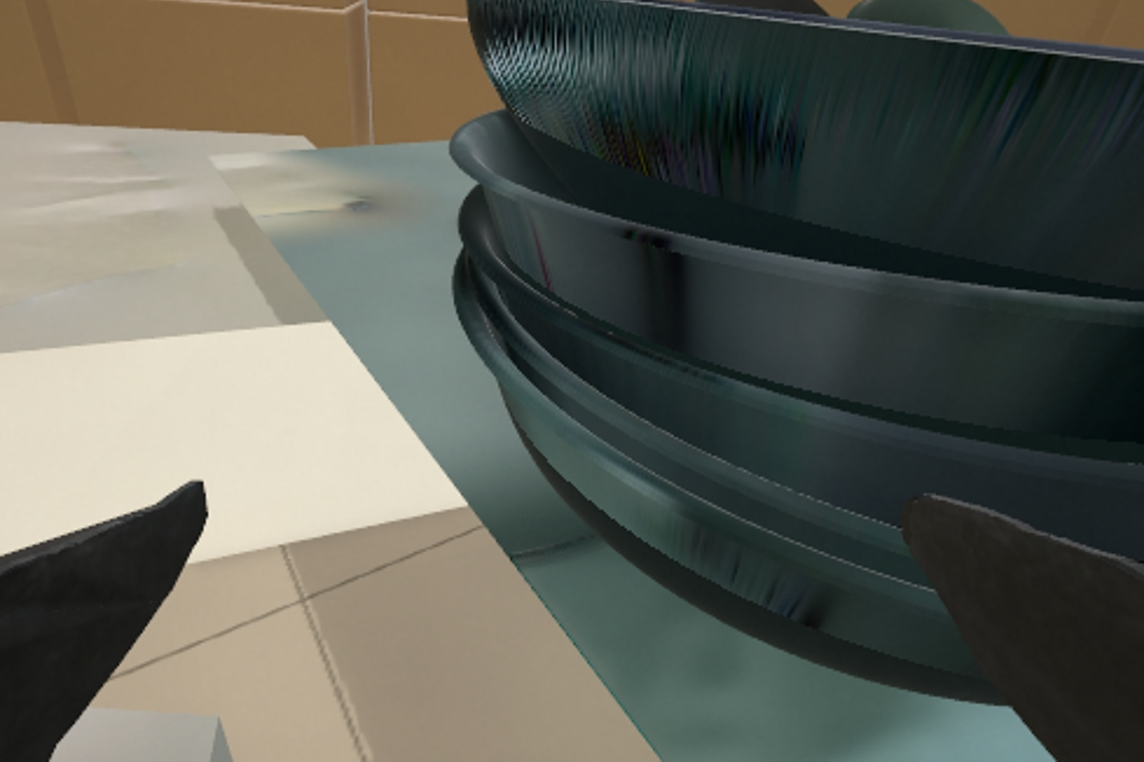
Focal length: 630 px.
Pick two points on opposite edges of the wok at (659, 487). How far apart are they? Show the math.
Real span ~ 15.2 cm
Edge pixels: (477, 354), (948, 698)
Span in pixels = sqrt((948 - 477)**2 + (698 - 354)**2) = 583 px
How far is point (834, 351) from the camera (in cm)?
12.7
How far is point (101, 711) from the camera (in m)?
0.318
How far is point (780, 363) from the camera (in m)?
0.135
